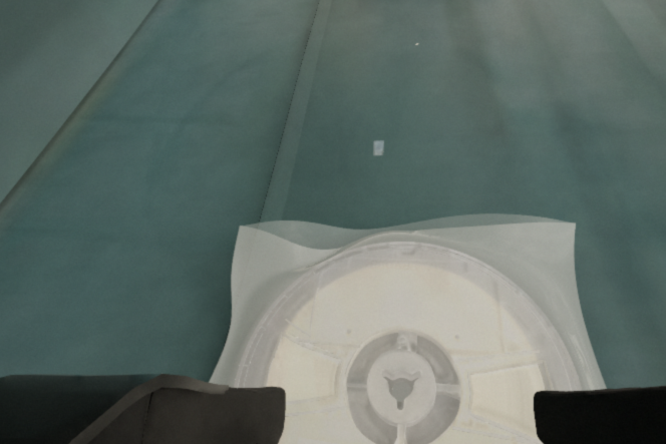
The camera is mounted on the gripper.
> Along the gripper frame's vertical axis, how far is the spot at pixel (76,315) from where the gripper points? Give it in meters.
Move 0.020m down.
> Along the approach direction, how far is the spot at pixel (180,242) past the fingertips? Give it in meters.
About 0.211m.
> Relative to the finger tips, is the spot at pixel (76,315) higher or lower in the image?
In the image, the spot at pixel (76,315) appears higher than the finger tips.
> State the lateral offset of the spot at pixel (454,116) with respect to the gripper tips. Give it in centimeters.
I'd say 6.9cm to the right.
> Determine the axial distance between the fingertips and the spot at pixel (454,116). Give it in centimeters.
Roughly 27.4cm ahead of the tips.
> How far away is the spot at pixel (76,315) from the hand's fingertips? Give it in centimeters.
I'd put it at 26.9cm.
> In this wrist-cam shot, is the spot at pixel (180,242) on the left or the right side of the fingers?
Left for the spot at pixel (180,242).
